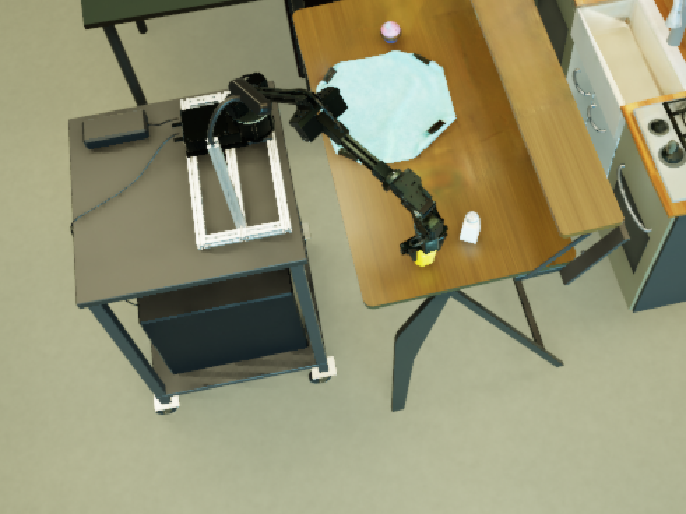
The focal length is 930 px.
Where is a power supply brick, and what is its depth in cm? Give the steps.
Location: (123, 129)
Edges: (82, 135), (146, 123)
Apparent span = sqrt((146 - 82)^2 + (135 - 123)^2) = 65 px
Real span: about 14.0 cm
Distance from the camera = focal length * real span / apparent span = 930 * 14.0 / 65 = 200.3 cm
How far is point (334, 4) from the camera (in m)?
2.232
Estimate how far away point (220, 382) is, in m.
2.385
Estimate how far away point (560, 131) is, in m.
1.856
